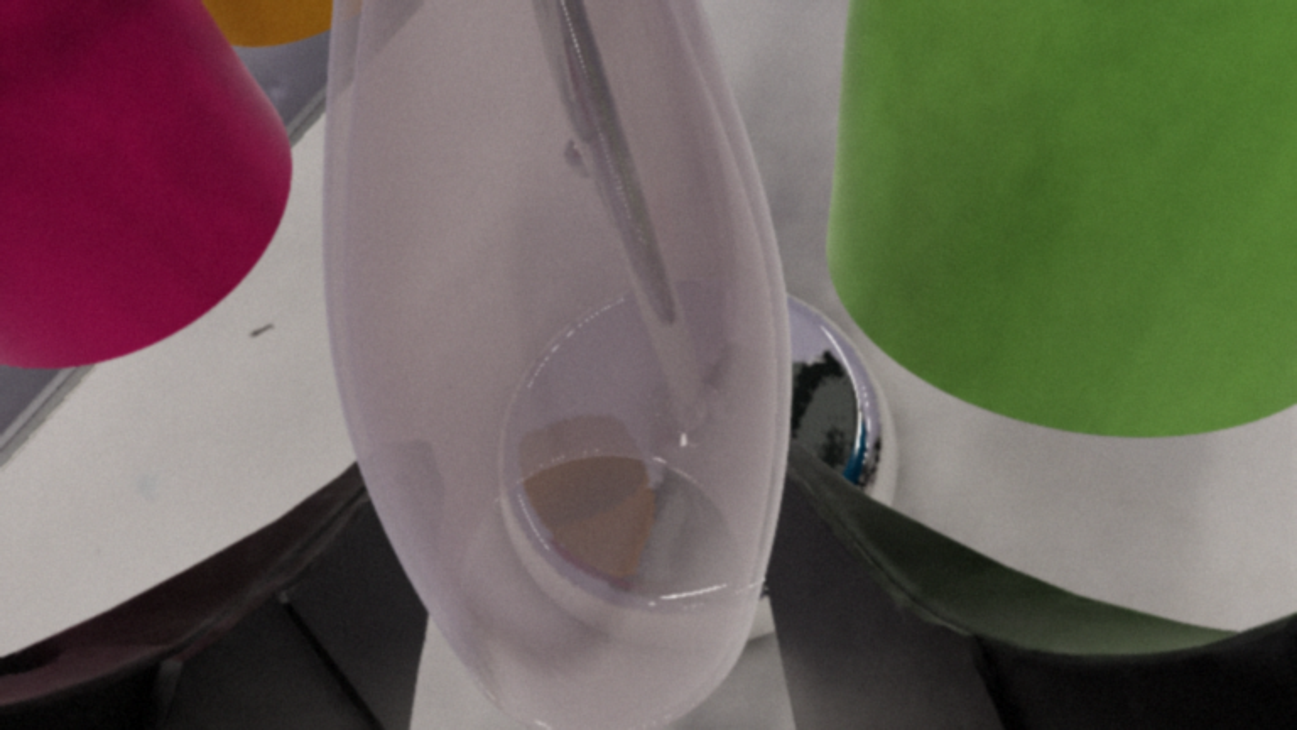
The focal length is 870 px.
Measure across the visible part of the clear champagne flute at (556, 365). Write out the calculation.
Actual span ≈ 4.5 cm
Endpoints: (333, 365), (792, 365)
Span in the image = 792 - 333 = 459 px
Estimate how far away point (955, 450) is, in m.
0.319
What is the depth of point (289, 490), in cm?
36.1
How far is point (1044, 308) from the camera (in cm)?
11.1
